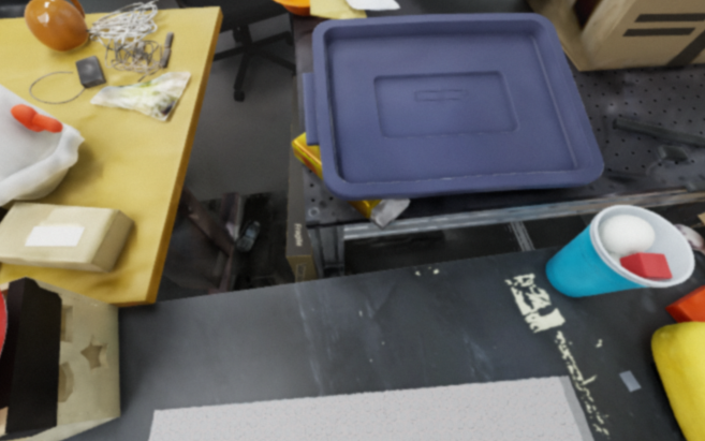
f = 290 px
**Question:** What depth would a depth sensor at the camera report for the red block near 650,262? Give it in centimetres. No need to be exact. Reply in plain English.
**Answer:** Roughly 32 centimetres.

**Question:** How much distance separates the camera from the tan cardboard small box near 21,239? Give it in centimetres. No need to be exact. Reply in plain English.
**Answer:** Depth: 38 centimetres.

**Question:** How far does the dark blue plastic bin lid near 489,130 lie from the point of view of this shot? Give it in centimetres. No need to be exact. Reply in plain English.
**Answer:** 41 centimetres from the camera.

